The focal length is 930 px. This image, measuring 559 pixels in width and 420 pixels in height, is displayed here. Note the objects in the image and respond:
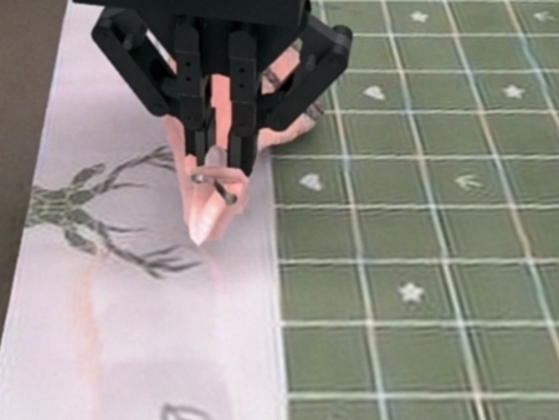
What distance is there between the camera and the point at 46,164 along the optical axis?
0.604 meters

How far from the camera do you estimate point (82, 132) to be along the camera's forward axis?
24.80 inches

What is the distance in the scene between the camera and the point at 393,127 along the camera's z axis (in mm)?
649

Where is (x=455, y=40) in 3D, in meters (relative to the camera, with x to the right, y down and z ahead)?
(0.135, -0.130, 0.730)

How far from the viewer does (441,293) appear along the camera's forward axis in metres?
0.540

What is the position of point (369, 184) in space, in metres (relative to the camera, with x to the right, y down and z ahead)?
(0.058, -0.016, 0.605)

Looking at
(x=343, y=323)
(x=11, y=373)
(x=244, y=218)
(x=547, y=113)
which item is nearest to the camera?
(x=11, y=373)

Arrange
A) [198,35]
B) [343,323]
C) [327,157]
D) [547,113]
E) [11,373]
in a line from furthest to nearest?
[547,113] → [327,157] → [343,323] → [11,373] → [198,35]

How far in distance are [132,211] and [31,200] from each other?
0.065 meters

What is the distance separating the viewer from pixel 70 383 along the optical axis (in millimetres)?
481

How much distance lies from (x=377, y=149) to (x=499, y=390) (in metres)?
0.199

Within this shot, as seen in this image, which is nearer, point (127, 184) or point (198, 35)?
point (198, 35)

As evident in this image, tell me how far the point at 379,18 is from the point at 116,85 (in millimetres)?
221

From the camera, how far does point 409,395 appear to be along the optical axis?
487mm

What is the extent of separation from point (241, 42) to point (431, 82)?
282 millimetres

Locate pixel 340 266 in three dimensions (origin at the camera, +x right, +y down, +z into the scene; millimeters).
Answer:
(36, 33, 551)

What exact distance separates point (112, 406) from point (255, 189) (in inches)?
7.20

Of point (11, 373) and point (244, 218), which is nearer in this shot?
point (11, 373)

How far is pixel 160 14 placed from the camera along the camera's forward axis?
1.453 feet

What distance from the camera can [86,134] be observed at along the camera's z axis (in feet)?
2.061

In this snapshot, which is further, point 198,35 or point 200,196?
point 200,196

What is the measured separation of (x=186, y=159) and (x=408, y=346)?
15.7cm

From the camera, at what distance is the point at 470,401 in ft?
1.597
